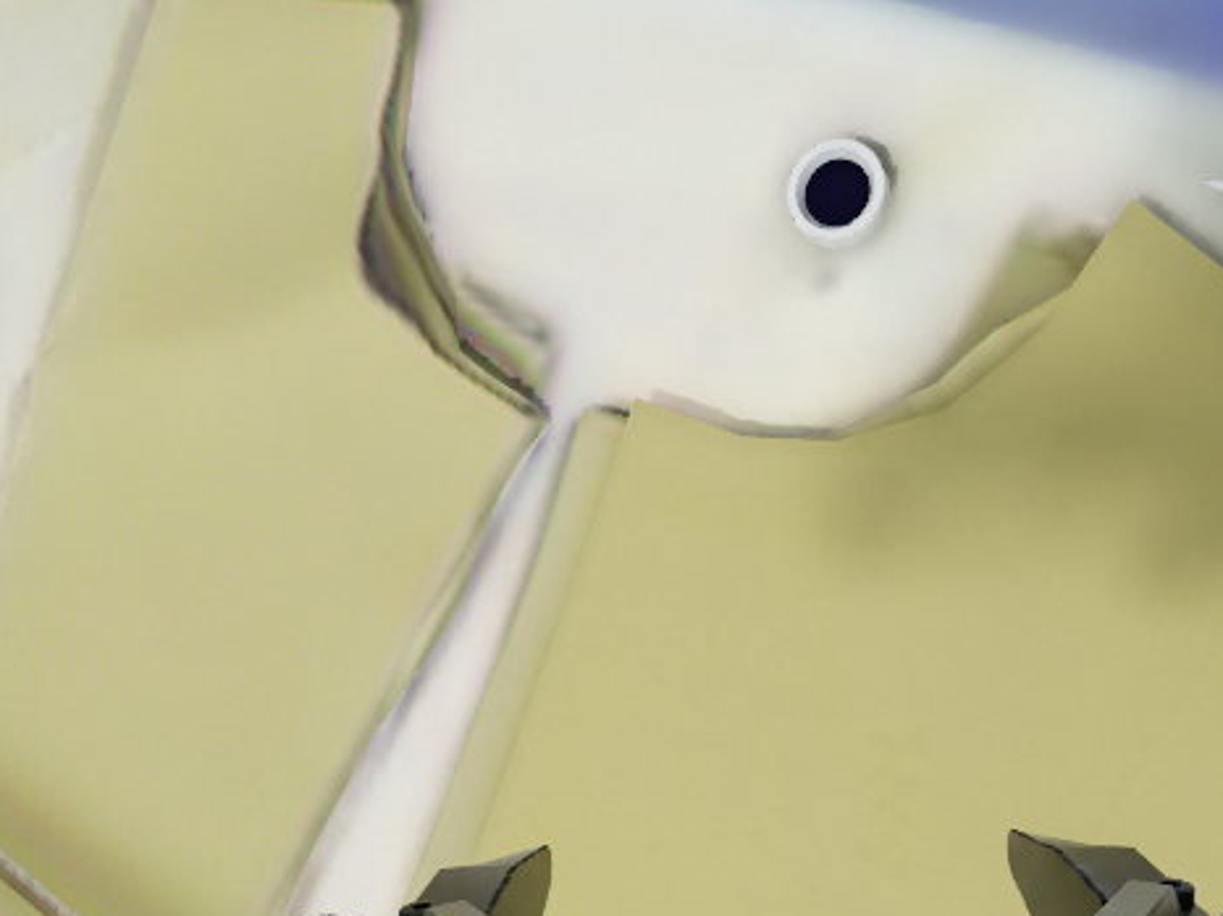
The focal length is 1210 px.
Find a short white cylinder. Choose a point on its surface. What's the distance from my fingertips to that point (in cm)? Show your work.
Where the fingertips would meet: pixel (777, 846), depth ~ 23.8 cm
Short white cylinder: pixel (822, 195), depth ~ 37.7 cm
Forward = object depth - fingertip depth = 37.7 - 23.8 = 13.9 cm
Right of the fingertips ~ 2.2 cm
Down from the fingertips ~ -17.8 cm
Total distance = sqrt(forward**2 + right**2 + down**2) = sqrt(13.9**2 + 2.2**2 + (-17.8)**2) = 22.7 cm
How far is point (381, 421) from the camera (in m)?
0.421
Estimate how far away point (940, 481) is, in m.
0.362
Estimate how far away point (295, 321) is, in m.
0.430
